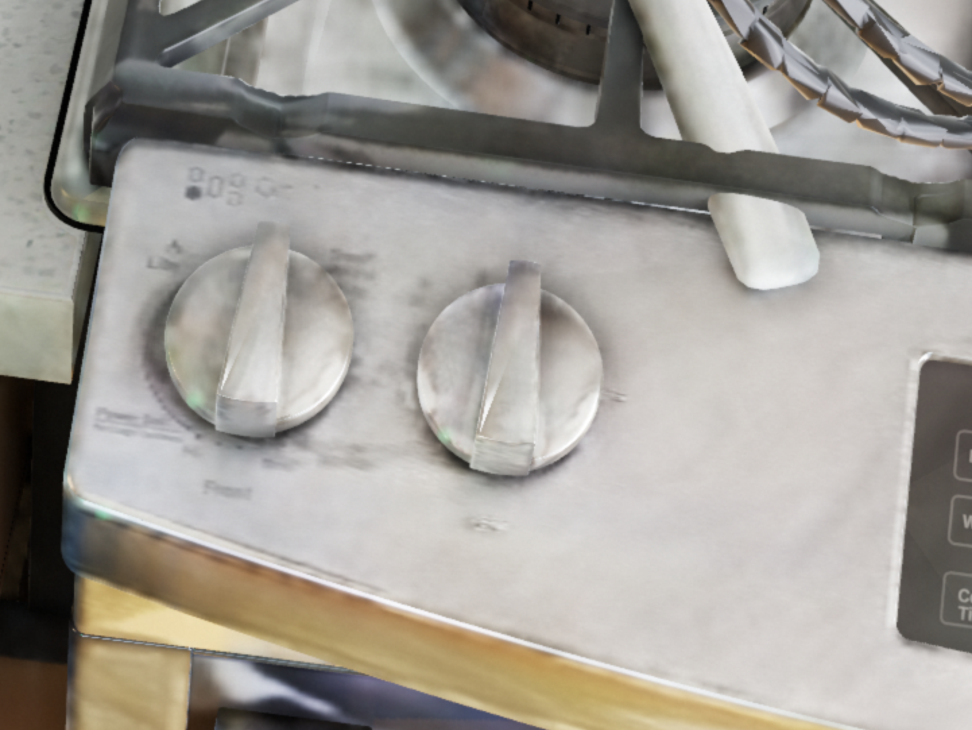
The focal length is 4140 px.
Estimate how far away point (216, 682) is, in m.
1.23
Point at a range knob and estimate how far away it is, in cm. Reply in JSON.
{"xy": [270, 309], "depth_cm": 111.0}
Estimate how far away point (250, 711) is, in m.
1.23
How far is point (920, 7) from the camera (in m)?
1.31
